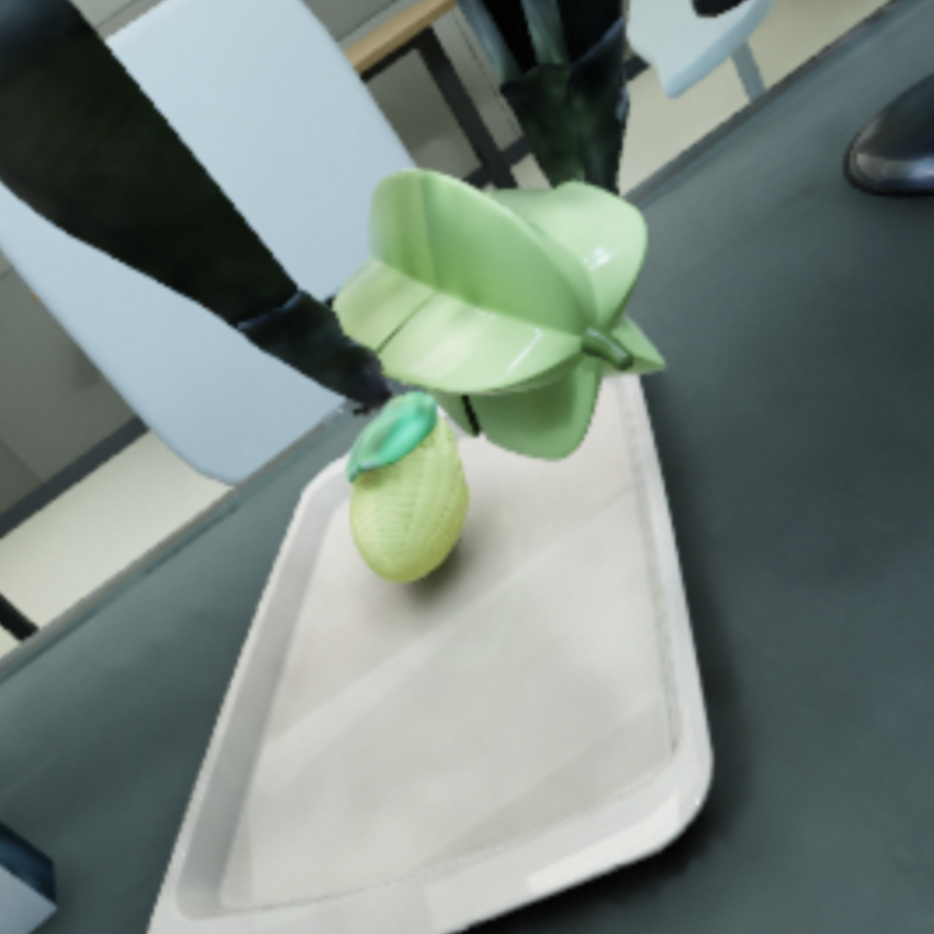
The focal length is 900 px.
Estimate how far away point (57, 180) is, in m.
0.10
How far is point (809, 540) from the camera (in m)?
0.22
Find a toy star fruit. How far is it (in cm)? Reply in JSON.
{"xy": [529, 372], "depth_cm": 13.4}
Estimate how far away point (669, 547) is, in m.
0.23
